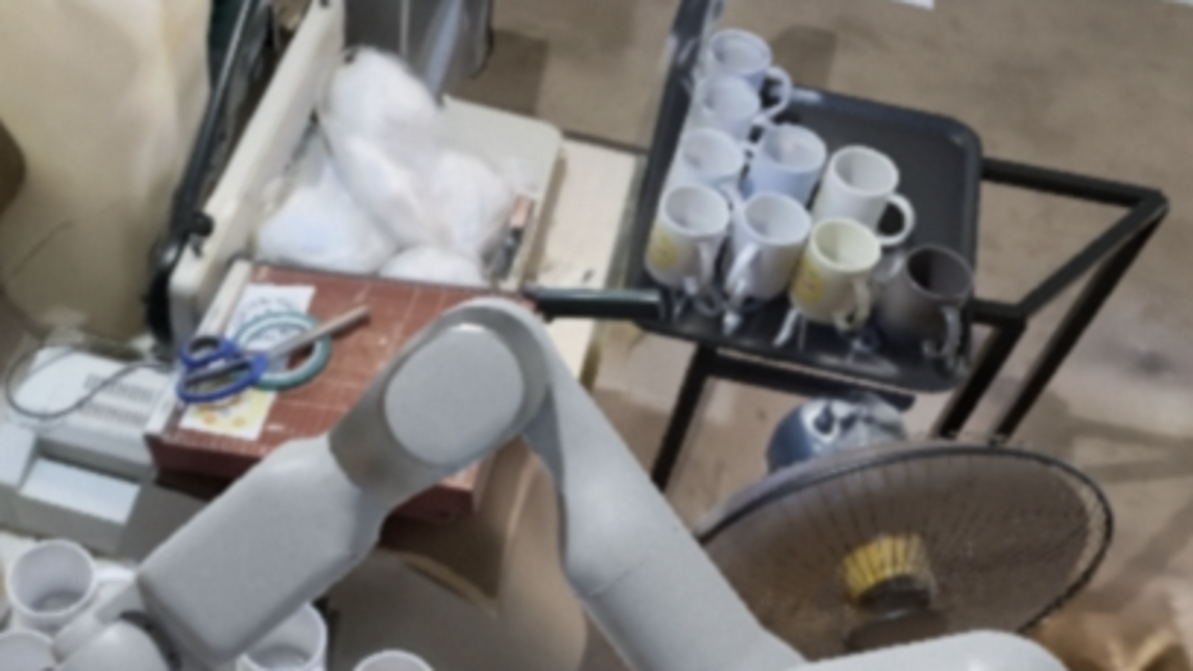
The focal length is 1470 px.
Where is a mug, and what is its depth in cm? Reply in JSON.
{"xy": [917, 325], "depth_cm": 174.9}
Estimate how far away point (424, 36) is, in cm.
185.7
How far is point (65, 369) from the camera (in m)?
1.506
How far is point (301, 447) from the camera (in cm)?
101.3
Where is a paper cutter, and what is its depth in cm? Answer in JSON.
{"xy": [240, 156], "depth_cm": 161.7}
